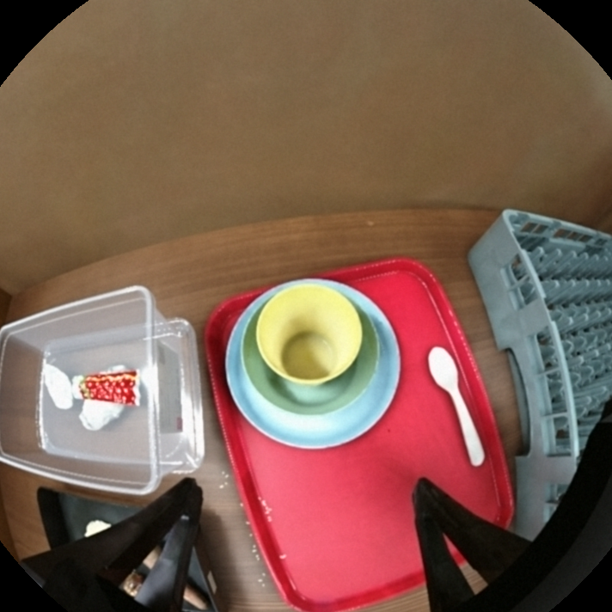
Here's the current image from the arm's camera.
Identify the one closer to the camera: the yellow cup @ x=291, y=324 or the white spoon @ x=437, y=363.
yellow cup
Which lies at a shorter distance from the camera: the grey dishwasher rack @ x=498, y=275 or the spot at pixel x=252, y=72?
spot at pixel x=252, y=72
please estimate depth for the spot at pixel x=320, y=443
Answer in mm. Leave out the unit.
237
what is distance of the spot at pixel x=439, y=505 to the camera
Answer in mm. Leave out the unit.
64
Of the spot at pixel x=454, y=398 and the spot at pixel x=338, y=181, which lies nearer to the camera?
spot at pixel x=454, y=398
Which is nearest the camera out of the spot at pixel x=500, y=228 and the spot at pixel x=449, y=251?
spot at pixel x=500, y=228
